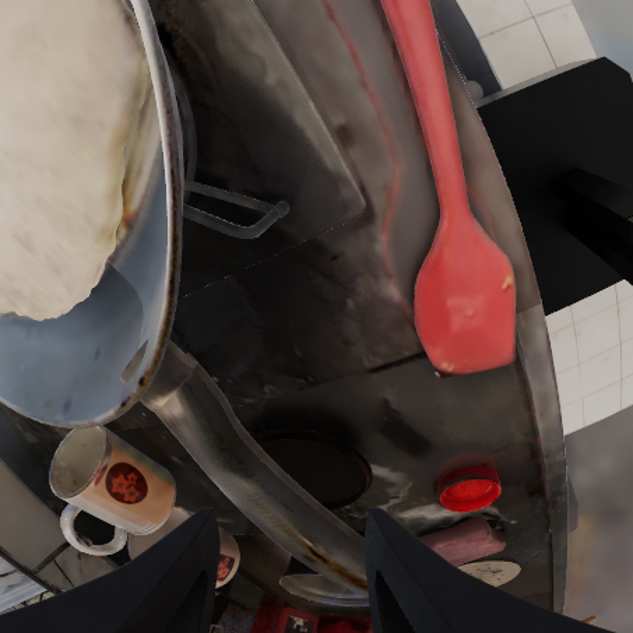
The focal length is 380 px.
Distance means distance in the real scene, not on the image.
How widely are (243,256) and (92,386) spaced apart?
0.10 m

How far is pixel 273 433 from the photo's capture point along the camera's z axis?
0.27m

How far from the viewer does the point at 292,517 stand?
0.13 metres

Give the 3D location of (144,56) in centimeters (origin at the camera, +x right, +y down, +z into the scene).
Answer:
(-5.5, -8.2, 9.4)

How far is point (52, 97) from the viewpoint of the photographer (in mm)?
102

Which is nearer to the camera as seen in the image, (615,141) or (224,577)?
(224,577)

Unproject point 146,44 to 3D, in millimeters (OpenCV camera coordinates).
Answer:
(-39, -62, 66)

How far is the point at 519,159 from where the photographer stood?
780 millimetres

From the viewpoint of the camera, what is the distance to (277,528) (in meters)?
0.13

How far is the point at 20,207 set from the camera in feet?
0.42

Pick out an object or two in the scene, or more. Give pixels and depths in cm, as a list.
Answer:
- printed mug [147,499]: 30.2 cm
- frying pan [98,377]: 15.7 cm
- red spatula [447,281]: 18.5 cm
- cooked food [23,85]: 10.0 cm

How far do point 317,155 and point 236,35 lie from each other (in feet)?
0.23

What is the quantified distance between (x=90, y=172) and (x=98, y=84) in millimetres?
33

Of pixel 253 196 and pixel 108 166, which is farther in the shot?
pixel 253 196

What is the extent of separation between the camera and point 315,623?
0.55 metres

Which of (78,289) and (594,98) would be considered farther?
(594,98)

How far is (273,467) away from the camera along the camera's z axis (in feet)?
0.44

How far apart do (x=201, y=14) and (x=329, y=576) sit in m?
0.26
